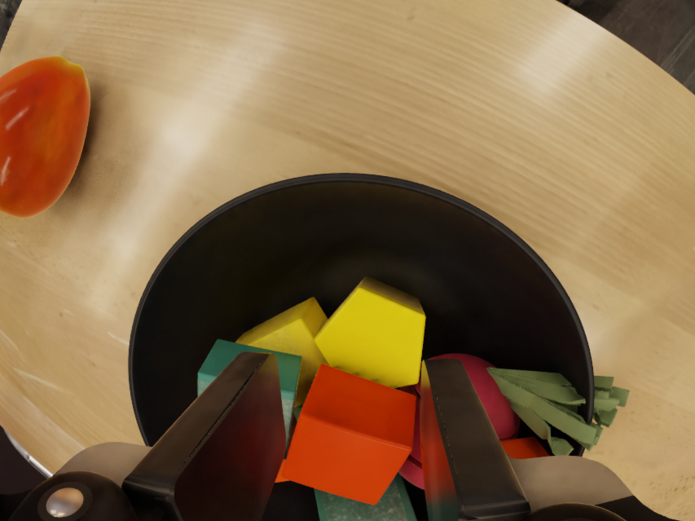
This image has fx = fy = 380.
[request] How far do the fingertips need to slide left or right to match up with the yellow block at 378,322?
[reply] right 0.4 centimeters
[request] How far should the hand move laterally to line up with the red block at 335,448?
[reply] left 0.9 centimeters
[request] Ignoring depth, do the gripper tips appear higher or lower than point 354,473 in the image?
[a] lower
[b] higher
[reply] b
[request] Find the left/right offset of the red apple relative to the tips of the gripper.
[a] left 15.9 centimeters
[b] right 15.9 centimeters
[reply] a
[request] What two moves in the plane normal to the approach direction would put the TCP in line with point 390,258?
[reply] right 0.8 centimeters, then up 1.0 centimeters
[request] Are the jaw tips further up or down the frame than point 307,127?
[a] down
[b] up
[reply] a
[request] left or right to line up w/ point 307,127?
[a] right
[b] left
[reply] b
